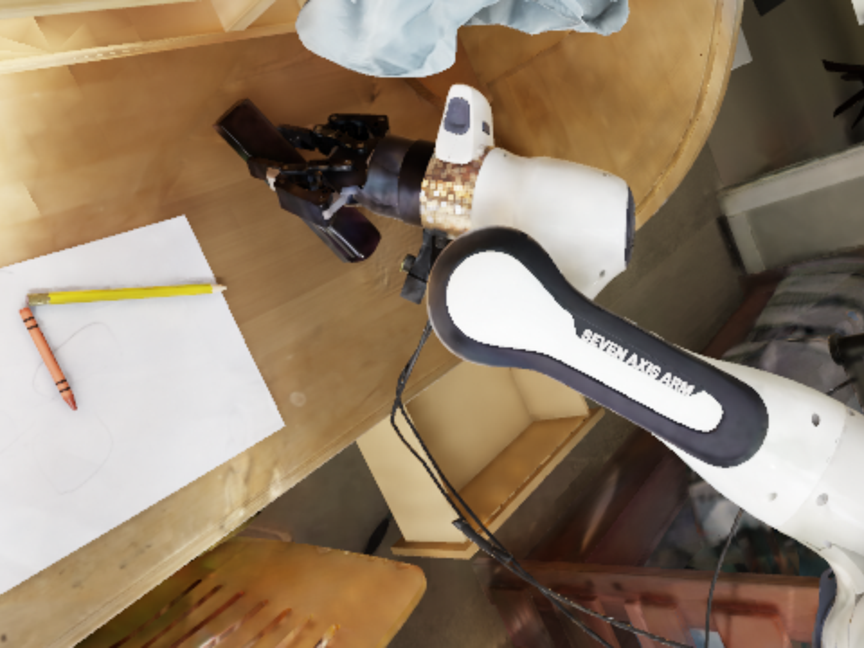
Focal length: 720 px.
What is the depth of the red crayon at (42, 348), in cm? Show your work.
True size ≈ 8.6 cm
Endpoints: (22, 308), (75, 410)
Apparent size = √((75 − 22)² + (410 − 308)²) = 115 px
Distance = focal length × true size / apparent size = 720 × 8.6 / 115 = 53.8 cm
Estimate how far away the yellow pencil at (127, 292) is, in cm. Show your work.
True size ≈ 16.0 cm
Endpoints: (25, 300), (226, 286)
Apparent size = √((226 − 25)² + (300 − 286)²) = 201 px
Distance = focal length × true size / apparent size = 720 × 16.0 / 201 = 57.3 cm
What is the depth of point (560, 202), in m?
0.57
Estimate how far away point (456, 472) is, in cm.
104.9
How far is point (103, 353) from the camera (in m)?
0.58
